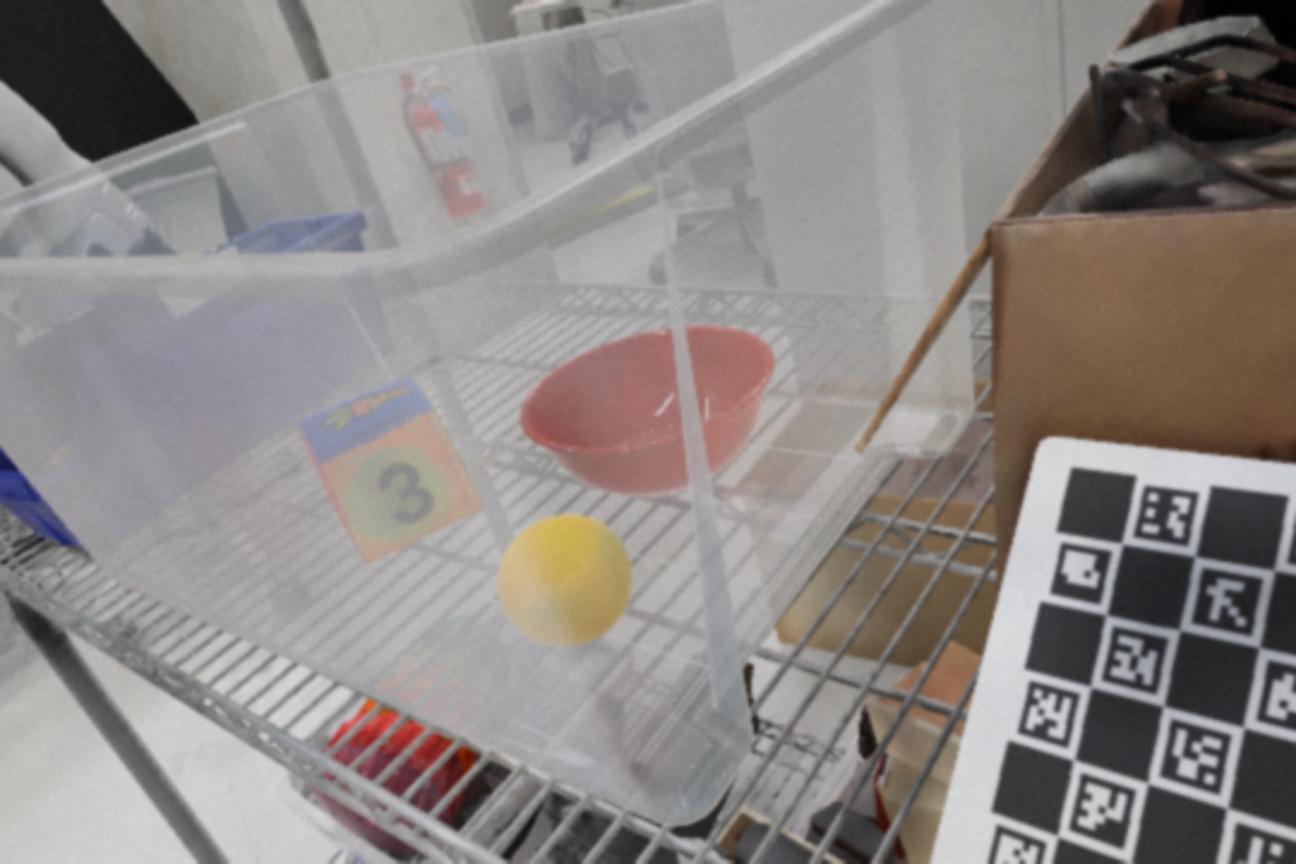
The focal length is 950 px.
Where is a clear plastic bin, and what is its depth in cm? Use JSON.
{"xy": [313, 320], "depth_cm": 27.6}
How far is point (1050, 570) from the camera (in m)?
0.290
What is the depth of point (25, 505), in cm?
70.2
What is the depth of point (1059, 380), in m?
0.296
